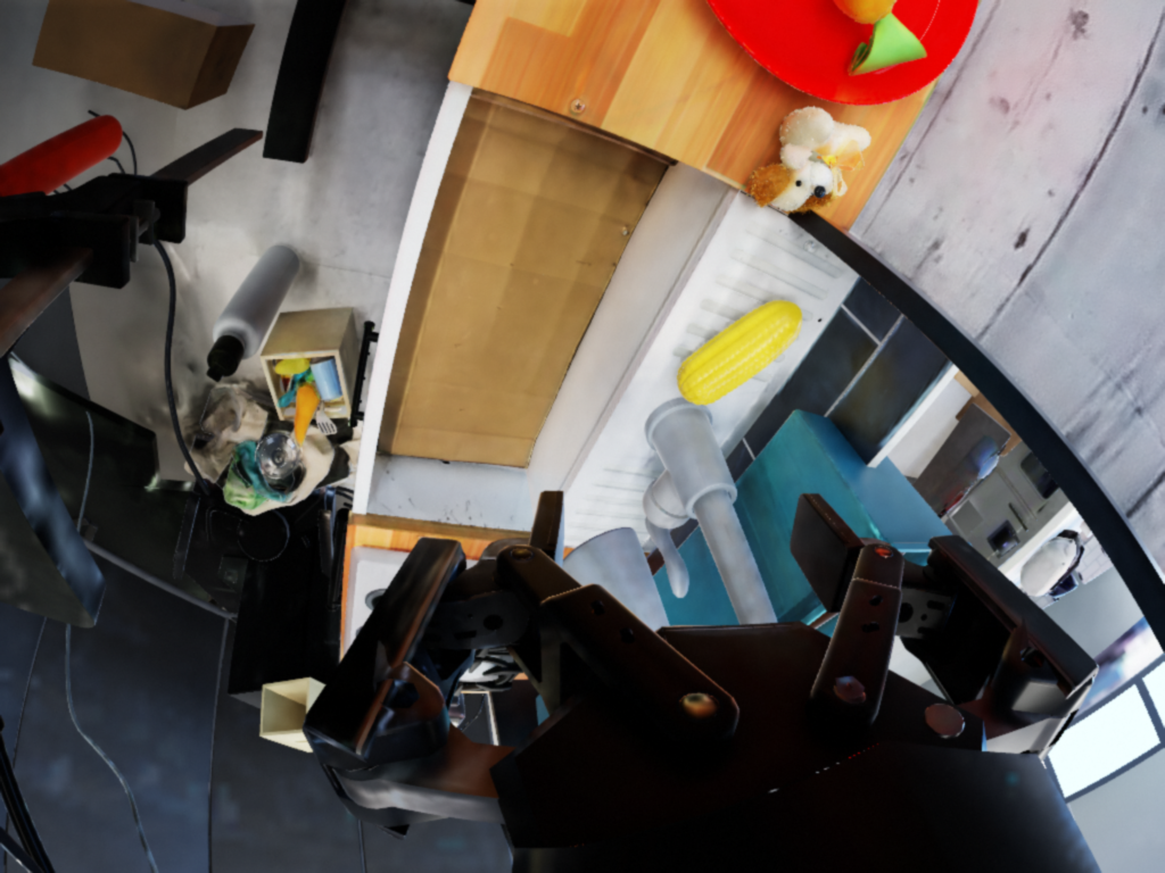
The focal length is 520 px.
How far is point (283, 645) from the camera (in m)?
0.88
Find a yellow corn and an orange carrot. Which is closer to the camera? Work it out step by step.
Yellow corn: at (723, 359), depth: about 30.3 cm
Orange carrot: at (891, 47), depth: about 16.9 cm
Compare the depths: 16.9 < 30.3
Answer: orange carrot
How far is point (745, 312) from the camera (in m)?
0.31
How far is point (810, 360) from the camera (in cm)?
33.9
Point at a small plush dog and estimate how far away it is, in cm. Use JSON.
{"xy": [825, 149], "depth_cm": 21.1}
